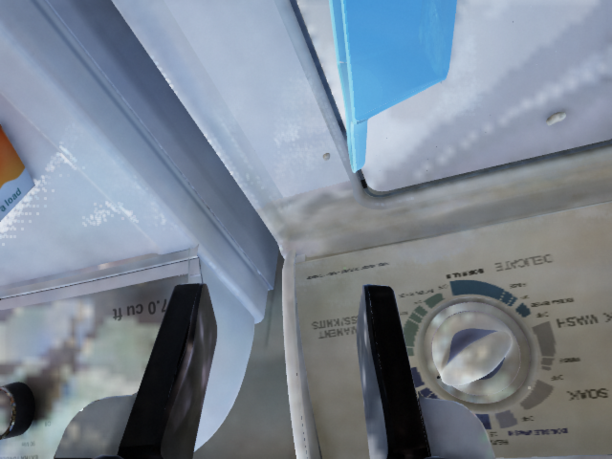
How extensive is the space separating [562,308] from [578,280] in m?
0.019

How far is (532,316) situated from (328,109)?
181 millimetres

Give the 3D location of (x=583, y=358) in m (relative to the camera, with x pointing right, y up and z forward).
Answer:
(0.166, -0.077, 0.239)

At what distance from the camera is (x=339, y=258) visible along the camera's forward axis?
1.006 ft

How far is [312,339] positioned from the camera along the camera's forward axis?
0.297 m

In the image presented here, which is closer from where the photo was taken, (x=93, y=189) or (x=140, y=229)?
(x=93, y=189)

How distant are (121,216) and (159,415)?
0.966 ft

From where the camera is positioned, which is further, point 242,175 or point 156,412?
point 242,175

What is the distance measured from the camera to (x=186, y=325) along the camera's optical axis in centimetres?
8.4

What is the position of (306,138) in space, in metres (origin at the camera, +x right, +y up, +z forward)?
(0.000, 0.060, 0.262)

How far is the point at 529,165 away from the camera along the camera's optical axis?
0.271 m

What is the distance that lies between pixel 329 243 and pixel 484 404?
6.01 inches

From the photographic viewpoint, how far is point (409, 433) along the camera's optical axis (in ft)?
0.224

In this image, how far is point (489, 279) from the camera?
26.4 cm

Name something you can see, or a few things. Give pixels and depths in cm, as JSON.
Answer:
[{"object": "washer cycle dial", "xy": [497, 362], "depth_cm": 22.8}, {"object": "blue plastic scoop", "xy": [374, 37], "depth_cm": 15.4}]

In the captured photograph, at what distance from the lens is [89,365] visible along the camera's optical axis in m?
0.370

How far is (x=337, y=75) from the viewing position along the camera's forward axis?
8.95 inches

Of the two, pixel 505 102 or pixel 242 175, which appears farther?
pixel 242 175
